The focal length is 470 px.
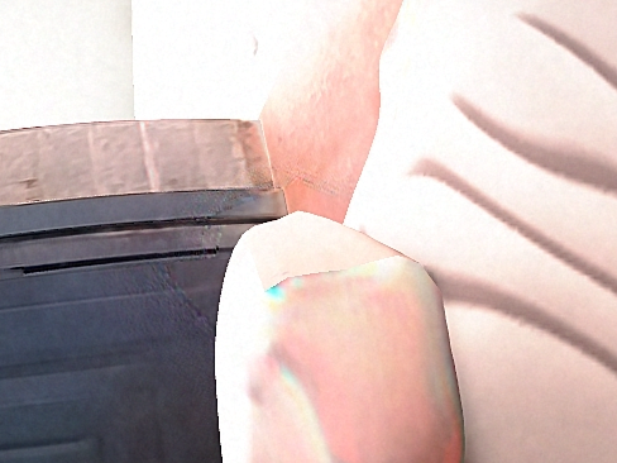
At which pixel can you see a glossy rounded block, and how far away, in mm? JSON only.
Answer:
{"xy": [317, 368], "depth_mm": 121}

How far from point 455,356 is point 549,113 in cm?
7.5

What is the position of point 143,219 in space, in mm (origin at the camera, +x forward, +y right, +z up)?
(483, -176, 17)

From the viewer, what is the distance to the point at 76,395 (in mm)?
395

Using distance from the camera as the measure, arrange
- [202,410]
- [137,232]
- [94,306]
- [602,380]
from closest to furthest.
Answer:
[602,380], [94,306], [202,410], [137,232]

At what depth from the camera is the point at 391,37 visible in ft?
0.71

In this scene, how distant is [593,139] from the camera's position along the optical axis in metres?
0.11

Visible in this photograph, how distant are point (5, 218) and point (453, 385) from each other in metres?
0.48

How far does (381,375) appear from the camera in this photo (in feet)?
0.38

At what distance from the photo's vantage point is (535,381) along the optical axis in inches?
4.37

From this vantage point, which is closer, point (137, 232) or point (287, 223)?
point (287, 223)

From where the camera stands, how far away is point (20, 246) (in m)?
0.43

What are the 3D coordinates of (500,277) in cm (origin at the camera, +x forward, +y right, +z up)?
(12.2, 5.3, -1.1)

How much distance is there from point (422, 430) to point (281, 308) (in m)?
0.05

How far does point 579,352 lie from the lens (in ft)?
0.35

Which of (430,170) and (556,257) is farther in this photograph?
(430,170)

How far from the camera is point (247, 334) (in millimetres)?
137

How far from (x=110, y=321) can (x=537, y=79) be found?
0.41m
